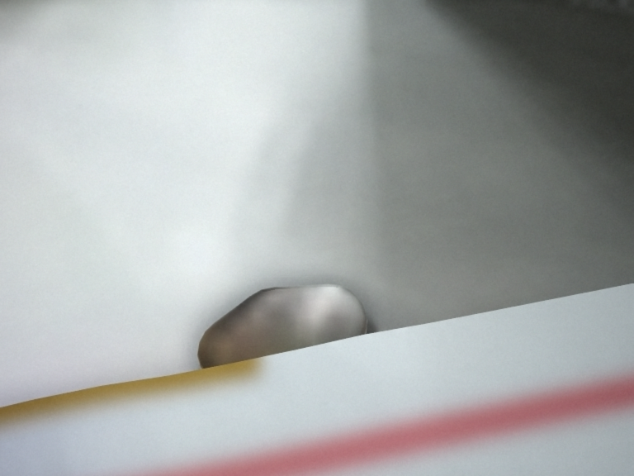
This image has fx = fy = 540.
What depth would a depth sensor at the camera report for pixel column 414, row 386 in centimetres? Close to 10.7 centimeters.
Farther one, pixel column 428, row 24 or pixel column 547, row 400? Pixel column 428, row 24, by depth.
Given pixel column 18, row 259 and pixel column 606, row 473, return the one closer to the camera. Pixel column 606, row 473, I think.
